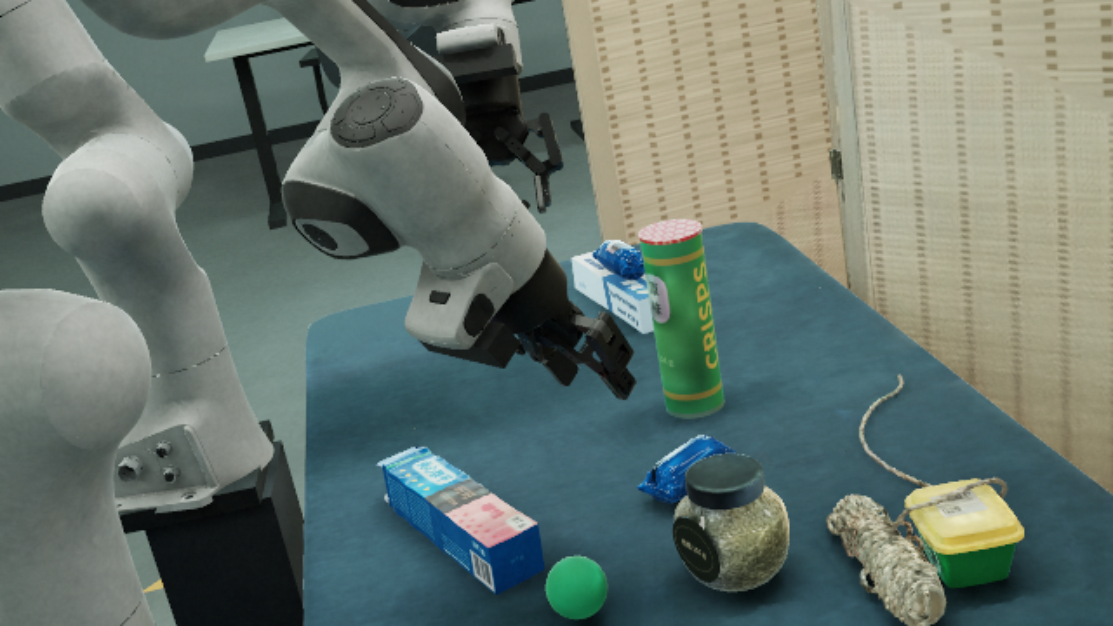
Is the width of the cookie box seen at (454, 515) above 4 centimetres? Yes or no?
Yes

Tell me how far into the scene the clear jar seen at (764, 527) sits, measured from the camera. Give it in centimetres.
About 101.8 centimetres

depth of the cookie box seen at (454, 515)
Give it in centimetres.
About 115.2 centimetres

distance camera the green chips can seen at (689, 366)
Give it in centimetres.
About 133.2 centimetres

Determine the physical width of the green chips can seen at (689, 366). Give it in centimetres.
About 6.4 centimetres

